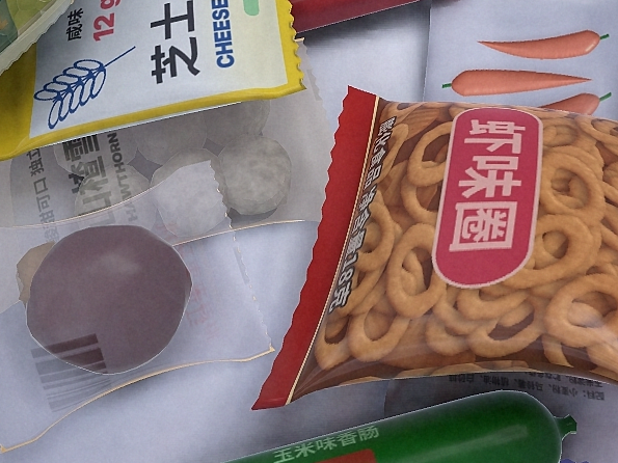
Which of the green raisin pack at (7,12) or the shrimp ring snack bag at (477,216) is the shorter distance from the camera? The shrimp ring snack bag
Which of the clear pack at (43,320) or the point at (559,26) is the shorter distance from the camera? The clear pack at (43,320)
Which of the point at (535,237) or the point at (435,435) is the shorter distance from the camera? The point at (535,237)
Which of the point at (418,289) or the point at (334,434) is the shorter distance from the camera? The point at (418,289)
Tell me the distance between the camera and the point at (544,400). 0.170 m
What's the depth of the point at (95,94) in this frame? 0.175 m
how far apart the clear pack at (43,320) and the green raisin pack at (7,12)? 0.065 m
